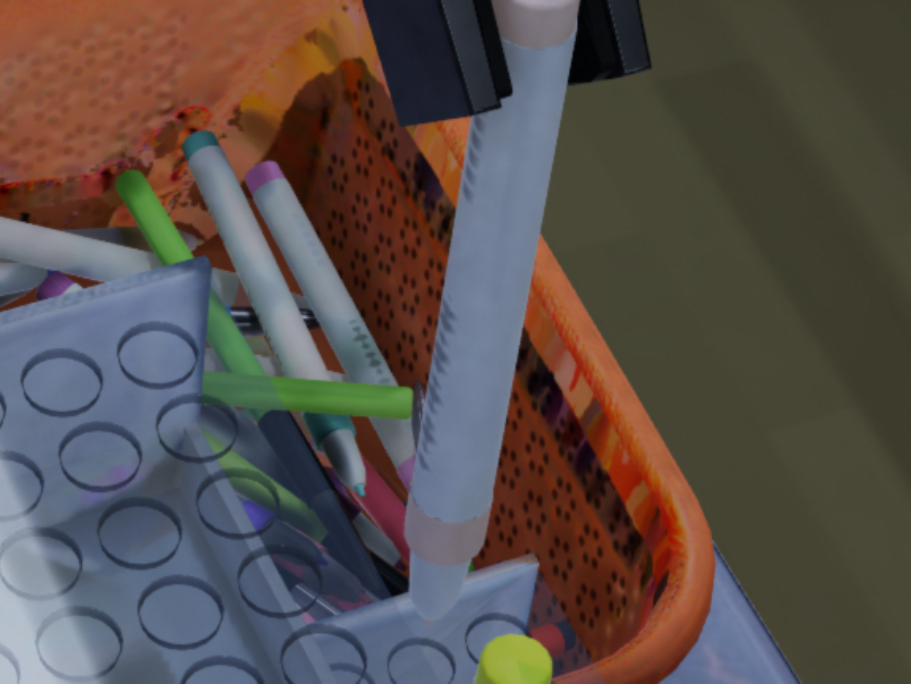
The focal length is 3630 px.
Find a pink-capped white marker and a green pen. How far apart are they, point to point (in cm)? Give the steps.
Pink-capped white marker: at (536, 64), depth ~ 42.2 cm
Green pen: at (340, 399), depth ~ 93.6 cm
Offset across the image ~ 5.0 cm
Depth offset = 93.6 - 42.2 = 51.4 cm
Straight-line distance = sqrt(offset across the image**2 + depth offset**2) = sqrt(5.0**2 + 51.4**2) = 51.6 cm
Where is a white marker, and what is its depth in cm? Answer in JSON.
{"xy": [245, 249], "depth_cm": 97.2}
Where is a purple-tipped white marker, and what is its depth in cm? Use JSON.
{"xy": [359, 364], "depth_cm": 95.8}
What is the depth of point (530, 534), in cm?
91.7
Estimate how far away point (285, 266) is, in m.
1.019
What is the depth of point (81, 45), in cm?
96.8
